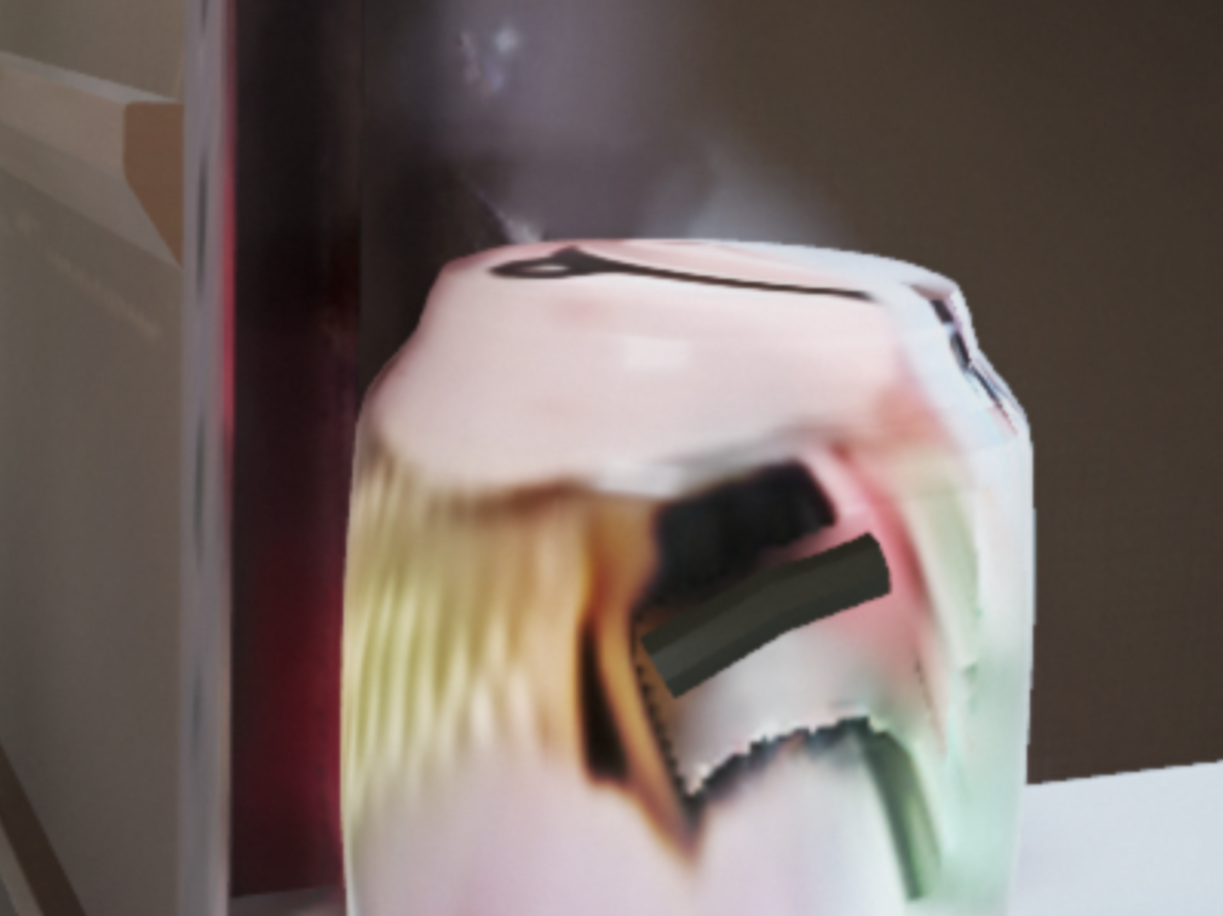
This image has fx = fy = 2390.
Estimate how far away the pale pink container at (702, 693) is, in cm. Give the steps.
Real span ≈ 10.9 cm
Edges: (340, 693), (1029, 693)
Span in pixels = 1029 − 340 = 689 px
Depth = focal length × real span ÷ span in pixels = 2390 × 10.9 ÷ 689 = 37.8 cm
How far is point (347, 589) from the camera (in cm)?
39.1
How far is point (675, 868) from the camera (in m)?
0.351
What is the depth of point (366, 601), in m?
0.379
